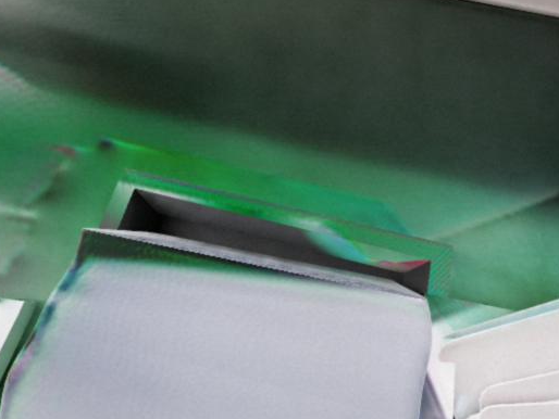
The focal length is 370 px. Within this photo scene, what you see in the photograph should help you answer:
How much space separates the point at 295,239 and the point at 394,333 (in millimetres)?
104

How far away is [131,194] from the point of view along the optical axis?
232 millimetres

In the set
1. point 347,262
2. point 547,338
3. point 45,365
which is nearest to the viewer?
point 45,365

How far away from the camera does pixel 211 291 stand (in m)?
0.162

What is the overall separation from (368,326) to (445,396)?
76 millimetres

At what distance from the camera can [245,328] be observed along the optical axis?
0.512 ft

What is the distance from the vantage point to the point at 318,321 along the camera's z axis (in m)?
0.157

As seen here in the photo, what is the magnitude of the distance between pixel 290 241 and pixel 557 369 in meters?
0.164

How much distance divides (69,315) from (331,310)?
4.39 inches

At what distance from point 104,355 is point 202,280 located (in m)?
0.049

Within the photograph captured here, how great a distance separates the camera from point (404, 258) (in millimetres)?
228

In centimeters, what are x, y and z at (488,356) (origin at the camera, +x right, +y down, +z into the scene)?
(11.2, 7.9, 19.6)

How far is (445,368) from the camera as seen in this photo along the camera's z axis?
196 mm

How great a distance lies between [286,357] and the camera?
0.152 m

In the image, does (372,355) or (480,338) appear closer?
(372,355)

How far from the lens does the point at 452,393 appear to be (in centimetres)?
19.2

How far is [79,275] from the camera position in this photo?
16.3cm

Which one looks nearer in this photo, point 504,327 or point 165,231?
point 504,327

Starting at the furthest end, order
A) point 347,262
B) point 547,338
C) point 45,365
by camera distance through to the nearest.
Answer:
point 347,262 → point 547,338 → point 45,365

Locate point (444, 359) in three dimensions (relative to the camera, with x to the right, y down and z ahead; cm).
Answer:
(8.8, 8.1, 19.7)

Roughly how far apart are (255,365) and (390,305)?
0.063 m

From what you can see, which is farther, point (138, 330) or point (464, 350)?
point (464, 350)

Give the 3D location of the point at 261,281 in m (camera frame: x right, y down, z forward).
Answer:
(-0.008, 0.032, 0.164)
